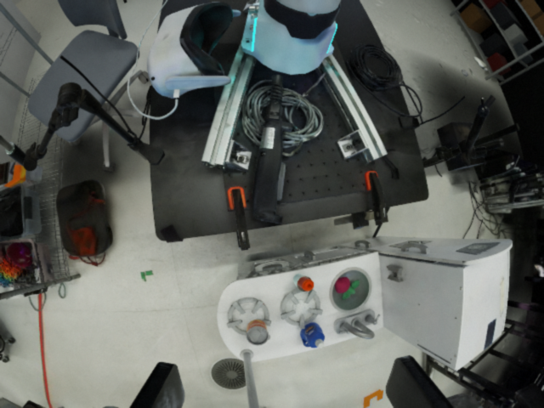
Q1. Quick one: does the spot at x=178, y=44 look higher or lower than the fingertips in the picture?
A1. higher

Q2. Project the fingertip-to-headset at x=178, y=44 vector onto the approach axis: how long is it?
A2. 21.2 centimeters

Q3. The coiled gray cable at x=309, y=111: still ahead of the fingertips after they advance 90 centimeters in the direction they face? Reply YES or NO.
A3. NO

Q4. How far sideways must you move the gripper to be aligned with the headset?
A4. left 14.2 centimeters

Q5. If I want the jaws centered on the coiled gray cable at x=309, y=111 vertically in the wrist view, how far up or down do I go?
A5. up 21.6 centimeters

